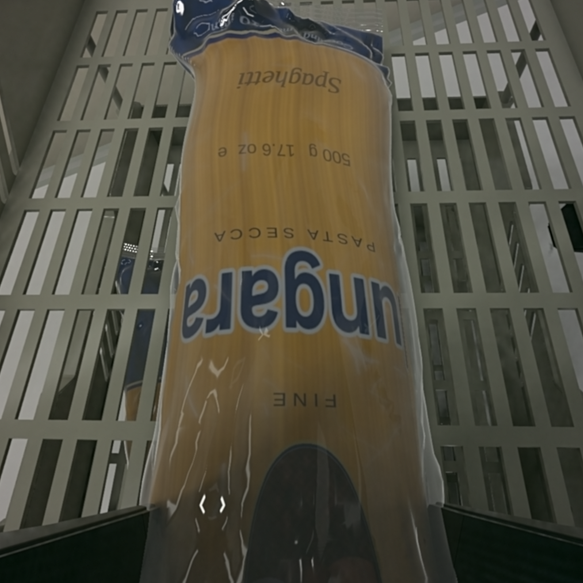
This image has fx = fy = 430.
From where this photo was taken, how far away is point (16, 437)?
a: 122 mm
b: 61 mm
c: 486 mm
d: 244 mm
a
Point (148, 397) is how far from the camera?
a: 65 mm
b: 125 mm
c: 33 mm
b
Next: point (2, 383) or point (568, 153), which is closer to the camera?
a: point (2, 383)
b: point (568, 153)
b
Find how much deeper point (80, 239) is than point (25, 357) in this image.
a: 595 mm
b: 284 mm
b
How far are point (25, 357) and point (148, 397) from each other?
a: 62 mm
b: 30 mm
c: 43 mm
c
